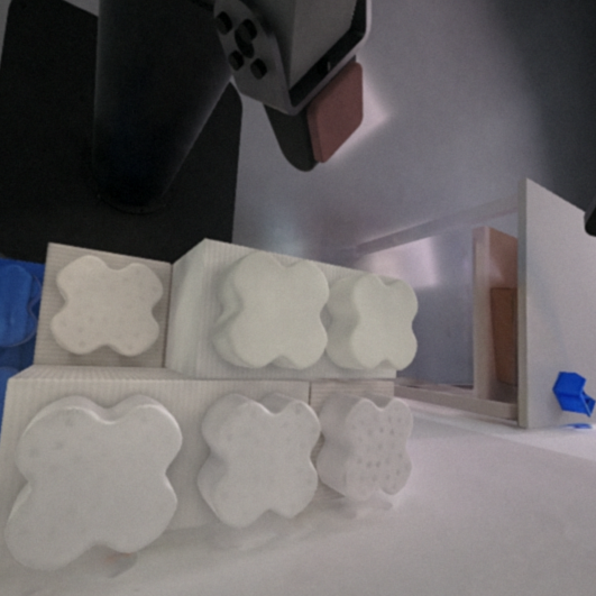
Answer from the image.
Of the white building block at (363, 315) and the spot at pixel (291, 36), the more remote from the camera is the white building block at (363, 315).
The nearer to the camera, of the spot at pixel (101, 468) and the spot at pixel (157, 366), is the spot at pixel (101, 468).
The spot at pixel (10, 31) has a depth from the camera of 702 millimetres.
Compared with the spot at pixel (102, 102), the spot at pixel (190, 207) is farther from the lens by 368 millimetres.
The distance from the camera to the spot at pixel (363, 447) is 394 millimetres.
